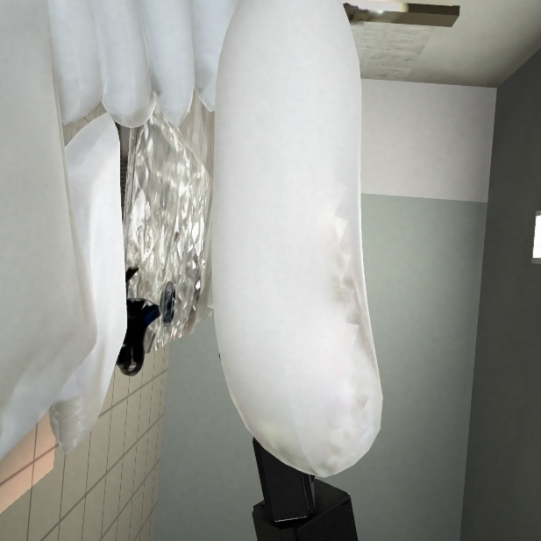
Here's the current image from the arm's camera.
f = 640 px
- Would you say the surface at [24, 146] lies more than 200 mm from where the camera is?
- yes
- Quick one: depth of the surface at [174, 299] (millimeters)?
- around 1468 mm
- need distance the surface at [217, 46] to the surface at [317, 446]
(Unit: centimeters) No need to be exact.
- around 46 cm
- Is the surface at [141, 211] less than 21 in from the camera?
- no
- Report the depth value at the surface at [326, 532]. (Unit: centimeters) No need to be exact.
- around 75 cm
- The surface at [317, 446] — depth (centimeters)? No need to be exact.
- around 23 cm
